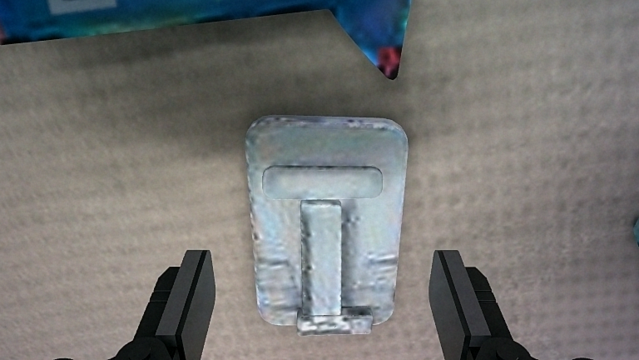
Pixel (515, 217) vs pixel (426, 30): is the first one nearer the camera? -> Nope
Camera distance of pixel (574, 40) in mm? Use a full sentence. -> The camera sees pixel (574, 40) at a depth of 193 mm.
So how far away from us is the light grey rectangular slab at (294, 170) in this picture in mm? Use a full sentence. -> In camera coordinates, the light grey rectangular slab at (294, 170) has a depth of 207 mm.
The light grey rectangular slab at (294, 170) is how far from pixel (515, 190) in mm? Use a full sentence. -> The distance from pixel (515, 190) to the light grey rectangular slab at (294, 170) is 100 mm.
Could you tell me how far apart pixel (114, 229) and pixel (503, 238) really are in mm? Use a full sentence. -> The distance of pixel (114, 229) from pixel (503, 238) is about 182 mm.
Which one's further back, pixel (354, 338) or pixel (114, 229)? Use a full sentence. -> Between pixel (114, 229) and pixel (354, 338), the one that lies farther from the camera is pixel (354, 338).
